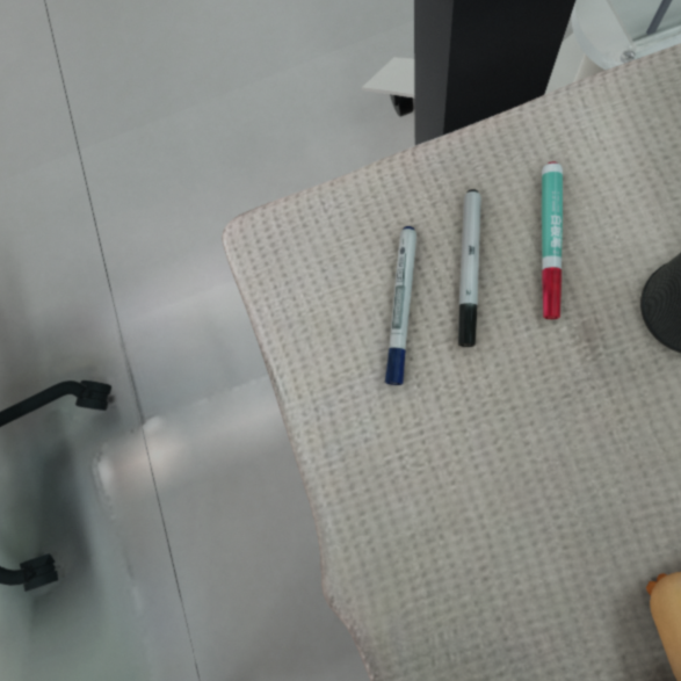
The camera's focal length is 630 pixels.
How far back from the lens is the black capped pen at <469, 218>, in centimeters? 55.7
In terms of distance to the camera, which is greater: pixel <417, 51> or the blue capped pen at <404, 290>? pixel <417, 51>
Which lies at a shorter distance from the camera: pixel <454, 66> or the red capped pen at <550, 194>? red capped pen at <550, 194>
